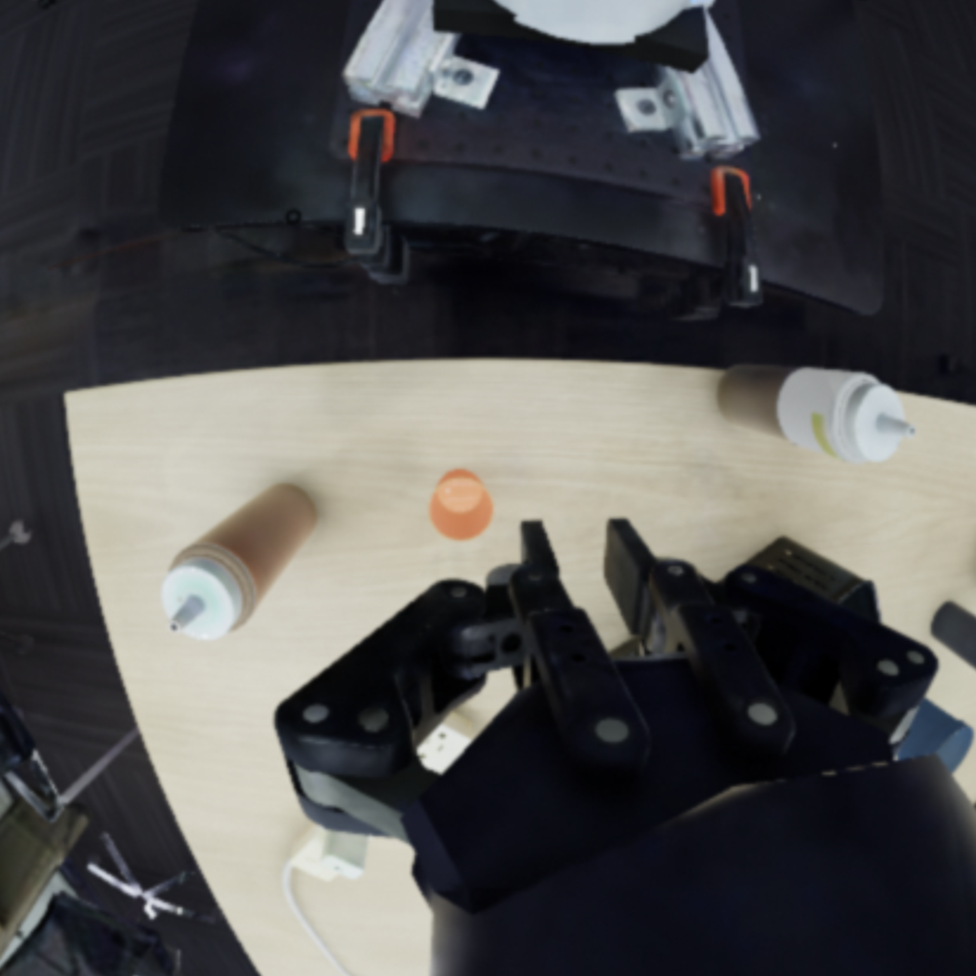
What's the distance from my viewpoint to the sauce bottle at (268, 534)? approx. 286mm
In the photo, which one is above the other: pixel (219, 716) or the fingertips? the fingertips
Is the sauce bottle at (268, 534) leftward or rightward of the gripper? left
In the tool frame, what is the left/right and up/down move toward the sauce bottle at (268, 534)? left by 144mm and down by 44mm
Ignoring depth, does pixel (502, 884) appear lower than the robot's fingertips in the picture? yes
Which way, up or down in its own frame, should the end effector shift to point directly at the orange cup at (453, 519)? down
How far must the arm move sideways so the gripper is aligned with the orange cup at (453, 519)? left by 43mm
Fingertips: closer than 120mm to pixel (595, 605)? no
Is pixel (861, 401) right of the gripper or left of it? right
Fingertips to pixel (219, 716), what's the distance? approx. 402mm
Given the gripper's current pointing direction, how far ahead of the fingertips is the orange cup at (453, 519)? approx. 179mm
